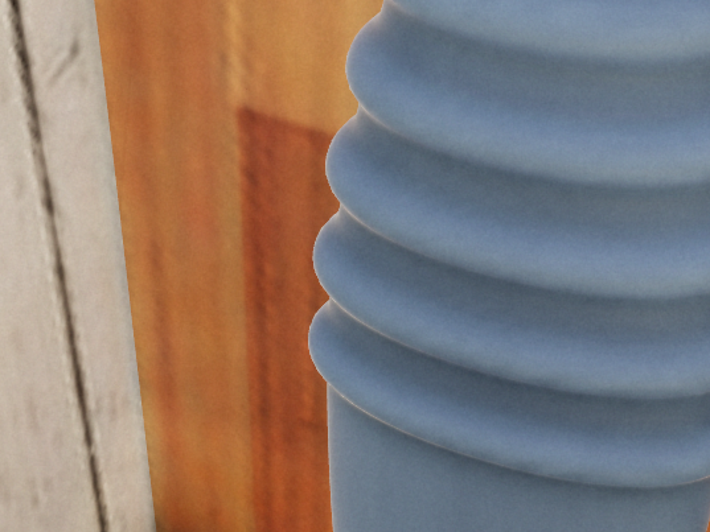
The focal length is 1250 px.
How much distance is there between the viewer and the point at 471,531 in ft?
0.206

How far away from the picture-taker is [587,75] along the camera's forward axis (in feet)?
0.164

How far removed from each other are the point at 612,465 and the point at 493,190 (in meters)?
0.014

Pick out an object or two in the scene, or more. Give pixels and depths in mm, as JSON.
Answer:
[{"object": "spoon", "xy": [603, 223], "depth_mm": 52}]

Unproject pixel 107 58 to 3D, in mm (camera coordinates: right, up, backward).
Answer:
(-31, 26, -166)

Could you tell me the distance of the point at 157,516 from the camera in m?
0.223

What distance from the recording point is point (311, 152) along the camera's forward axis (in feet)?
0.528

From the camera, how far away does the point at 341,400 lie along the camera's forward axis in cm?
6.5

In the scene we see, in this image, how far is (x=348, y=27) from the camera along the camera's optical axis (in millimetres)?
148

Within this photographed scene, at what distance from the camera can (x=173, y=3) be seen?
157 mm

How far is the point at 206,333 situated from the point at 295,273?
0.073 ft

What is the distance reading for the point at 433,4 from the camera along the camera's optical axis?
5.1cm

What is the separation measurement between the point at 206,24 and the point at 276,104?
0.041ft

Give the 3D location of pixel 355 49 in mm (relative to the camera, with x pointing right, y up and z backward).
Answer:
(0, 10, -58)
